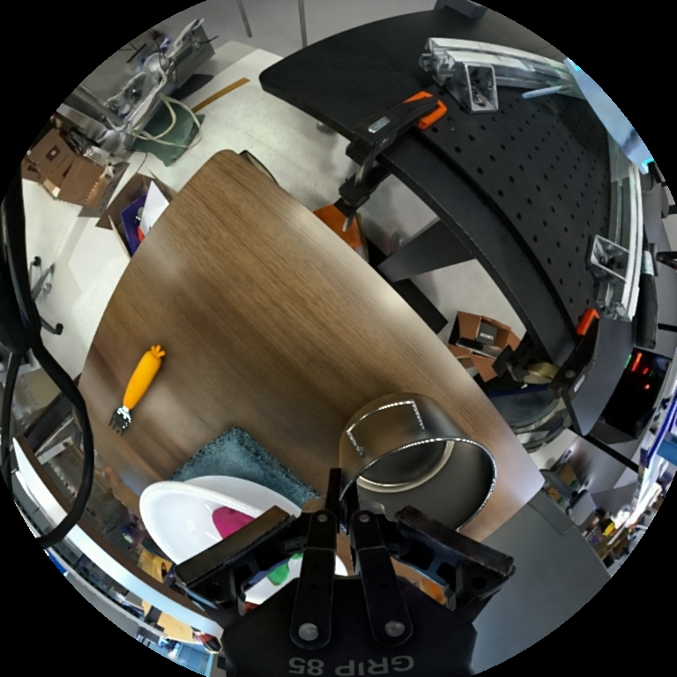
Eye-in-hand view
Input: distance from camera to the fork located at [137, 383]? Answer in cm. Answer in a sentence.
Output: The range from the camera to the fork located at [137, 383] is 19.7 centimetres.
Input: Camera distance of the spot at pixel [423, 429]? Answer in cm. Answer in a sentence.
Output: In camera coordinates, the spot at pixel [423, 429] has a depth of 11.3 centimetres.
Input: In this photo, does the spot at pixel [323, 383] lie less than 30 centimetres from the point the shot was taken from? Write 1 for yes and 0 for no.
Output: 1
